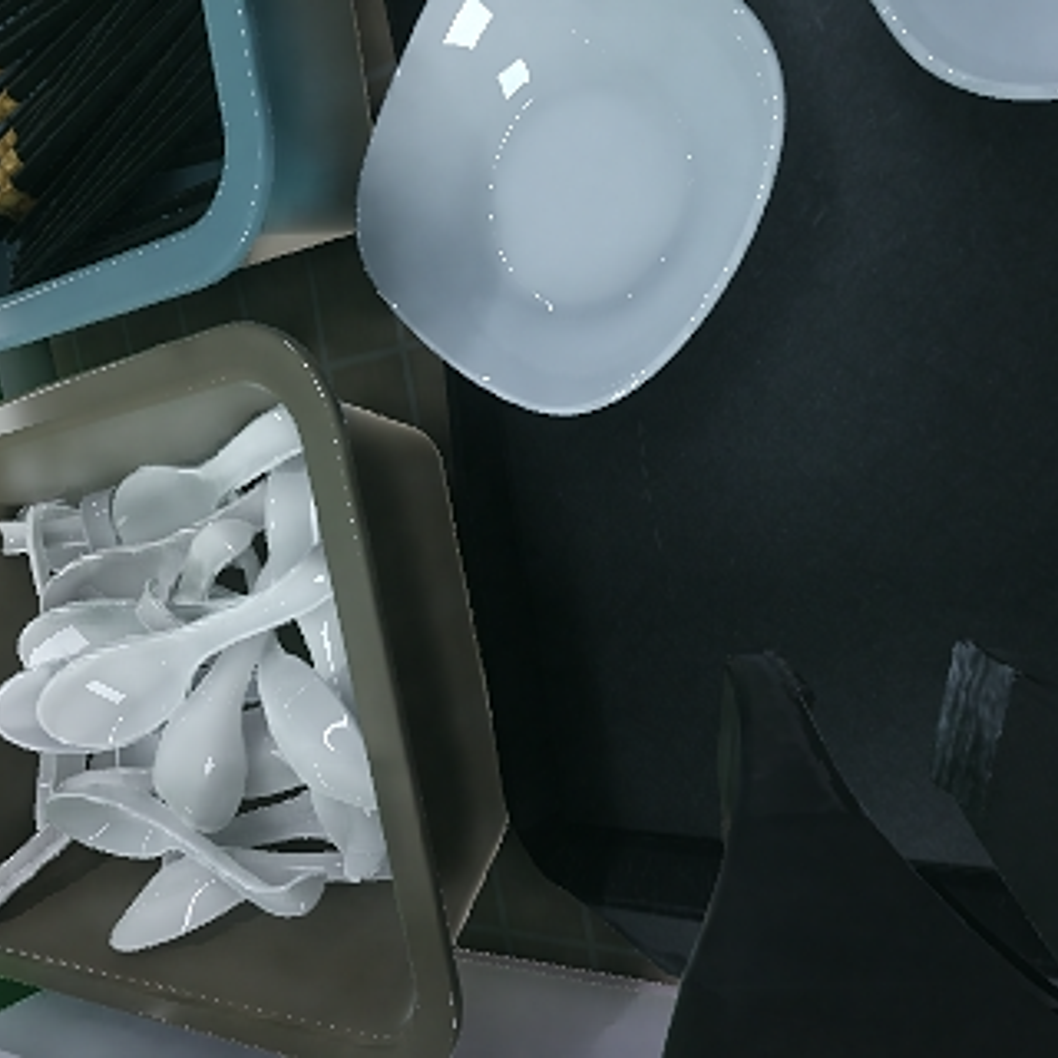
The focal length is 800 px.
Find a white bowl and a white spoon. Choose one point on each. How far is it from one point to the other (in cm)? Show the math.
White bowl: pixel (567, 259), depth ≈ 25.6 cm
White spoon: pixel (206, 788), depth ≈ 29.5 cm
Difference in the image plane ≈ 22.6 cm
Depth difference = 29.5 - 25.6 = 3.9 cm
Distance = sqrt(difference in the image plane^2 + depth difference^2) = sqrt(22.6^2 + 3.9^2) = 22.9 cm
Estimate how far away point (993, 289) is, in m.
0.208
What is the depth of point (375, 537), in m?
0.237
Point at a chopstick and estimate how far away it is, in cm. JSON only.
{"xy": [87, 21], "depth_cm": 33.6}
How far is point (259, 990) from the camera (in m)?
0.268
